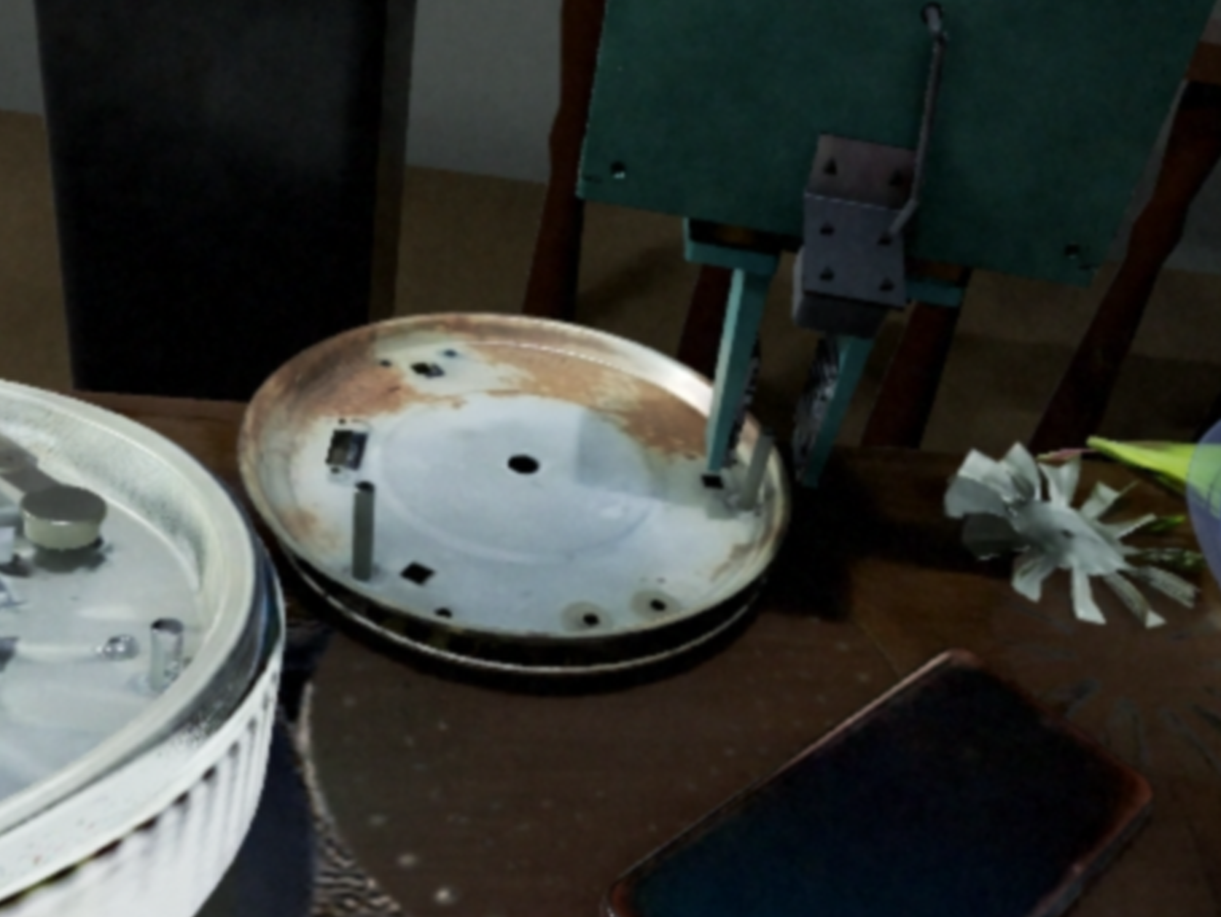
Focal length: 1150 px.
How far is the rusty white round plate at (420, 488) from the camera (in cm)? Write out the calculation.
Actual size ≈ 18.4 cm
Opposite edges: (239, 439), (790, 517)
Size in pixels = √((790 - 239)² + (517 - 439)²) = 556 px
Distance = focal length × actual size / size in pixels = 1150 × 18.4 / 556 = 38.1 cm
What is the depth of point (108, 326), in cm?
53.1
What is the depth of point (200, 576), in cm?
26.0
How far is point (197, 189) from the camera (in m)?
0.497
